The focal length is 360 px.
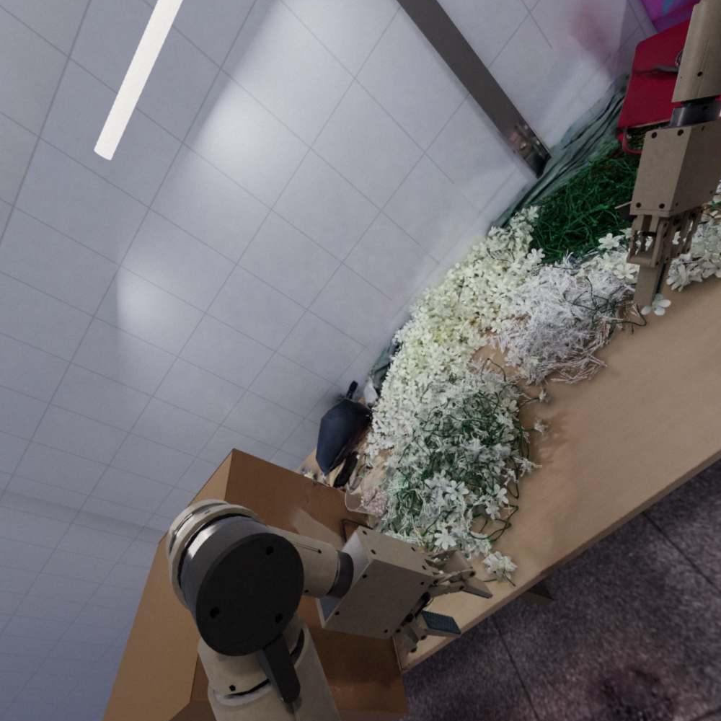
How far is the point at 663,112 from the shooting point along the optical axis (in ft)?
2.162

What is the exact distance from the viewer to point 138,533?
1235 mm

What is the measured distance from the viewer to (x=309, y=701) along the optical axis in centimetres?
22.3

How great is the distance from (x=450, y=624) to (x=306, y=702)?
24.9 cm

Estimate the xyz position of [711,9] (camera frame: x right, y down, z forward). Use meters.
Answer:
(0.305, -0.305, 0.315)

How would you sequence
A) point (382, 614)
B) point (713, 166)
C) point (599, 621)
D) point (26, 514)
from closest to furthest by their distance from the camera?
point (382, 614)
point (713, 166)
point (599, 621)
point (26, 514)

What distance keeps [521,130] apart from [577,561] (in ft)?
4.015

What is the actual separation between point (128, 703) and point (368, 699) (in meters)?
0.350

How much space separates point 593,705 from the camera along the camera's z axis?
938 millimetres

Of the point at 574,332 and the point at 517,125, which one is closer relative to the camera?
the point at 574,332

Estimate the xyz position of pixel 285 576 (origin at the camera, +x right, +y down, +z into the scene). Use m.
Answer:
(-0.041, 0.118, 0.194)

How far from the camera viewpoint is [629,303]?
57.6cm

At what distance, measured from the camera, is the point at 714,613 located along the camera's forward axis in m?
0.857

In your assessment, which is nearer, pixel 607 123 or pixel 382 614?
pixel 382 614

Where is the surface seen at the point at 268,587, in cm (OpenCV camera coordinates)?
(-4.9, 12.0, 18.8)

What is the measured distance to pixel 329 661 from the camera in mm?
517

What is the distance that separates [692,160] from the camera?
0.358 m

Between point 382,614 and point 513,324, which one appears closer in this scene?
point 382,614

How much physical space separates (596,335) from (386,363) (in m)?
0.512

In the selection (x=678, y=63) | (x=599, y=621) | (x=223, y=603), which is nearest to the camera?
(x=223, y=603)

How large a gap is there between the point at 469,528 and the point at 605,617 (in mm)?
794

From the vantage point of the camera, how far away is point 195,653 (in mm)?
434

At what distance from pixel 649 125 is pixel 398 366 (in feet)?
2.334
